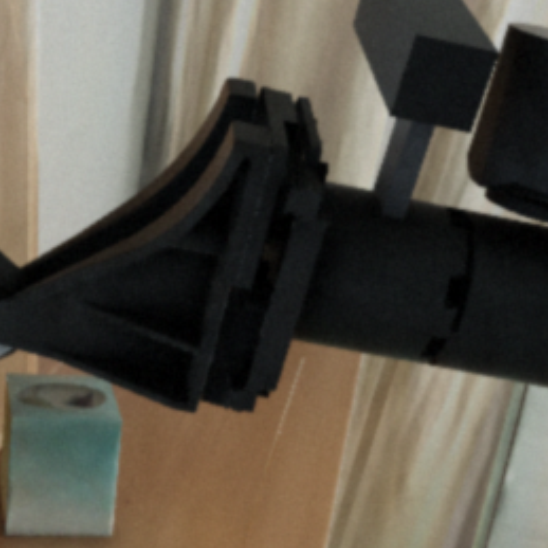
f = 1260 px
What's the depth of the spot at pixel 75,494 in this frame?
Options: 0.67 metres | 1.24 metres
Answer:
1.24 metres
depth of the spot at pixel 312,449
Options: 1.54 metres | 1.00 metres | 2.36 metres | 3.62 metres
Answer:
1.54 metres
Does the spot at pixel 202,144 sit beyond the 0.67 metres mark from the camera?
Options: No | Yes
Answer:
No
